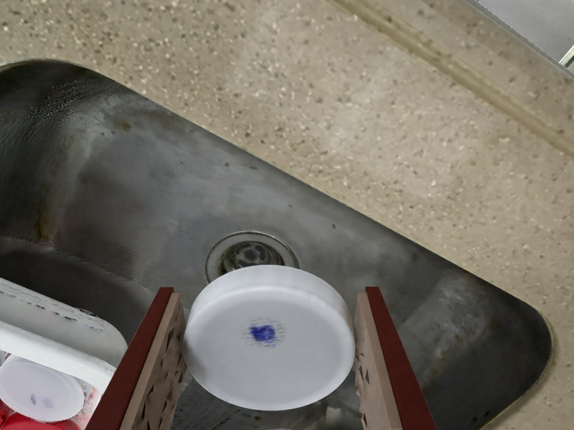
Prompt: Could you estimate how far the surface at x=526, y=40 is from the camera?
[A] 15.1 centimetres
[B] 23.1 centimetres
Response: B

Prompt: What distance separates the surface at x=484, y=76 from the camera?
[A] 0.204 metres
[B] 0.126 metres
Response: A

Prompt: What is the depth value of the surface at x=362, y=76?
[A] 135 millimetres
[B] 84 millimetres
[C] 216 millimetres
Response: C

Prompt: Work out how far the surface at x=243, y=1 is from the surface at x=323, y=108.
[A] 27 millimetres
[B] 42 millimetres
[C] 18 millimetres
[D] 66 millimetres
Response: D

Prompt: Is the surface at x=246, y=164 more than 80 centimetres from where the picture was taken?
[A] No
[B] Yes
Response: A

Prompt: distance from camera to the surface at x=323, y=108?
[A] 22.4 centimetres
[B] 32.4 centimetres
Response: A

